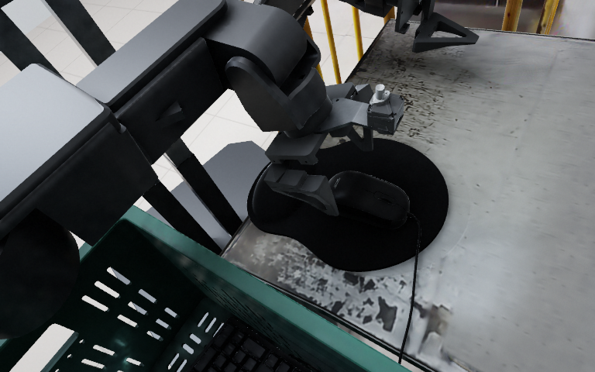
The scene depth at the black computer mouse @ column 358, row 193 is 447 mm.
The camera sees point column 84, row 39 at a depth of 632 mm.
The scene depth at point column 228, row 339 is 551 mm.
The distance between the camera and point column 325, row 261 comes out to 448 mm.
Between point column 481, row 250 and point column 413, row 99, the one that lies farther from the camera is point column 413, row 99.
